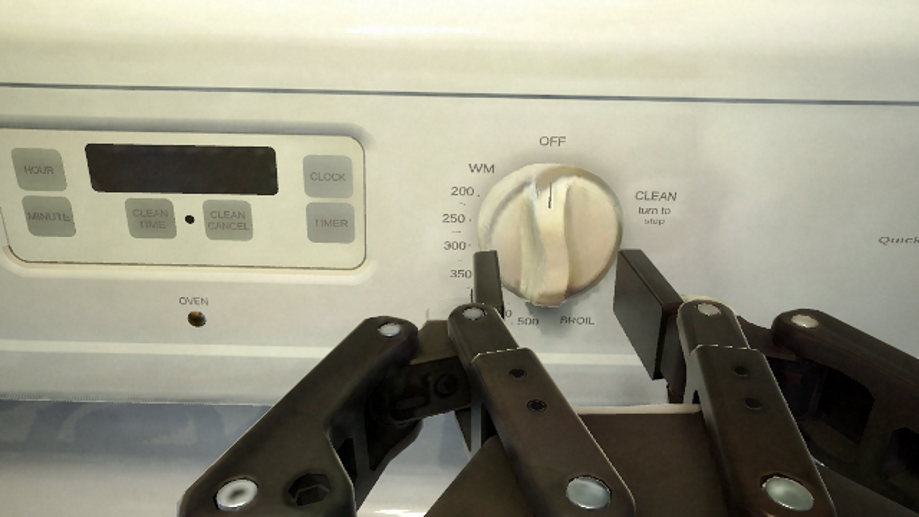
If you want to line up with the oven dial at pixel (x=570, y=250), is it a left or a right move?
Horizontally, the oven dial at pixel (x=570, y=250) is offset from the gripper to the right.

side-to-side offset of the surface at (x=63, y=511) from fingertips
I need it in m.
The lateral move that lines the hand up with the surface at (x=63, y=511) is 0.26m to the left.

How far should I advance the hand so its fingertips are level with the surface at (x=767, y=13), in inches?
Looking down the gripper's axis, the fingertips are behind the surface at (x=767, y=13) by 2in.

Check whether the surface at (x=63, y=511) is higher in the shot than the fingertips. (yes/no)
No.

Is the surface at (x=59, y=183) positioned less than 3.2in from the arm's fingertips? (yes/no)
no

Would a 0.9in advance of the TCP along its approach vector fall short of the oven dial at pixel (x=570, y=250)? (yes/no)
yes

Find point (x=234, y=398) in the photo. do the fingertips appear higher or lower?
The fingertips are higher in the photo.

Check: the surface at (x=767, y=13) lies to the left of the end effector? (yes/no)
no

